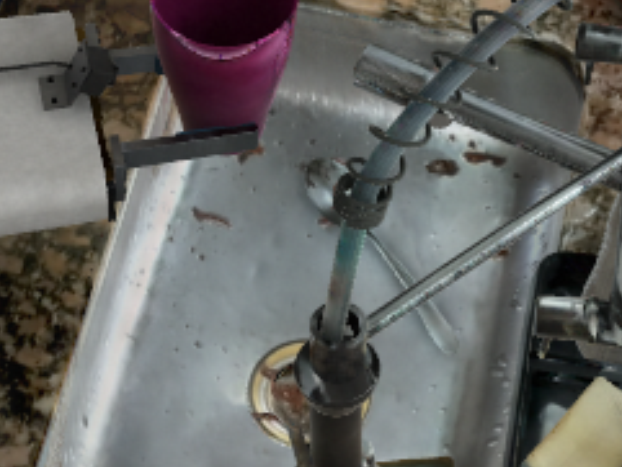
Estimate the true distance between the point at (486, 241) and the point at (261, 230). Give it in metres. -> approx. 0.61 meters
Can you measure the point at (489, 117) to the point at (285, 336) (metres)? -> approx. 0.49 meters
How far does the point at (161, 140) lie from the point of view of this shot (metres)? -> approx. 1.34 meters
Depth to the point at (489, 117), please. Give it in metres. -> approx. 1.15 meters
